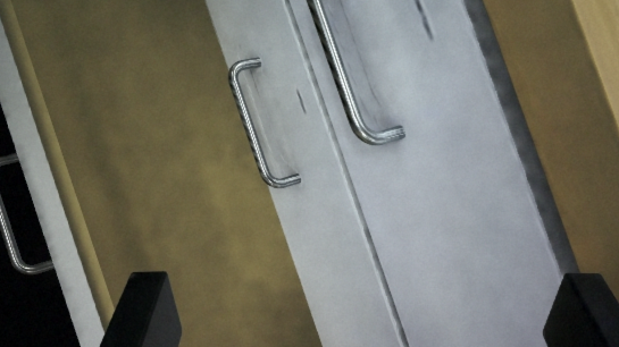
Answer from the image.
The segment joining point (342, 151) and the light grey drawer at (235, 6) has a length of 172 millimeters.
The distance between the lens and the light grey drawer at (235, 6) is 419 millimeters.
Looking at point (108, 338) and point (342, 151), the one further back is point (342, 151).
Going straight from point (440, 75) to point (536, 135) covers 62 millimeters.
The distance from the camera to point (308, 316) is 584 millimeters.
Of point (333, 250) and point (536, 135), the one with the larger depth is point (333, 250).
